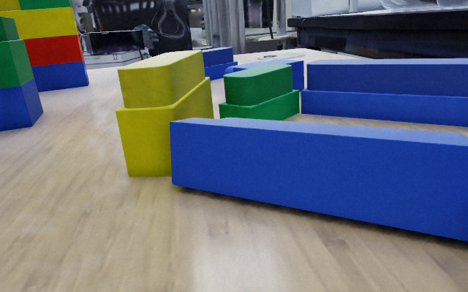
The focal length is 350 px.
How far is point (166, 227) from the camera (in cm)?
14.4
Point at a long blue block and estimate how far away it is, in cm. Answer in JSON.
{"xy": [348, 176], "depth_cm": 13.0}
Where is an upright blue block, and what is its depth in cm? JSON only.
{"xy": [367, 89], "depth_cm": 25.4}
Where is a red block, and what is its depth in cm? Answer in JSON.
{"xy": [41, 48], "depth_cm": 50.7}
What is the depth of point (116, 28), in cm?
176.2
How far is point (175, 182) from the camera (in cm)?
17.2
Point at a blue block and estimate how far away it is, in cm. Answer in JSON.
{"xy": [20, 104], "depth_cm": 31.6}
